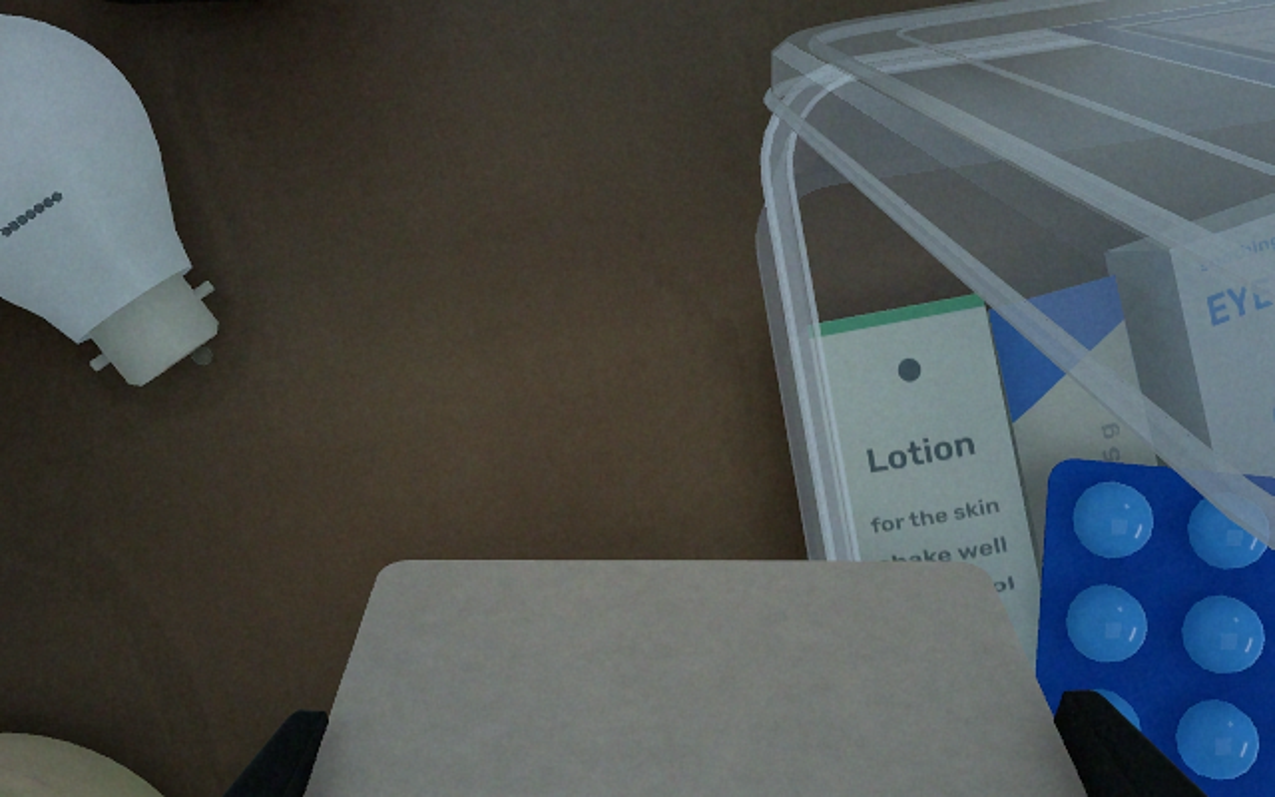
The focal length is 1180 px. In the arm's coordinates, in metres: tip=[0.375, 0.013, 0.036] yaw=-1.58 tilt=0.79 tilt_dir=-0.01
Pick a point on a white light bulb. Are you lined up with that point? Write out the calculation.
White light bulb: pixel (100, 285)
Going straight down, the gripper lands at: (666, 656)
Gap right in the image ≈ -0.096 m
Gap up in the image ≈ 0.062 m
Image right, in the arm's axes = (cos(yaw), sin(yaw)) = (cos(-1.58), sin(-1.58)) = (-0.009, -1.000)
Image up, in the arm's axes = (-sin(yaw), cos(yaw)) = (1.000, -0.009)
Move = gap right × image right + gap up × image up = -0.096 × (-0.009, -1.000) + 0.062 × (1.000, -0.009) = (0.063, 0.095) m
Goal = tip + move = (0.375, 0.013) + (0.063, 0.095) = (0.438, 0.108) m
Distance to move = √(0.063² + 0.095²) = 0.114 m
Lined up (within 0.02 m)? 0.114 ≥ 0.02, so no
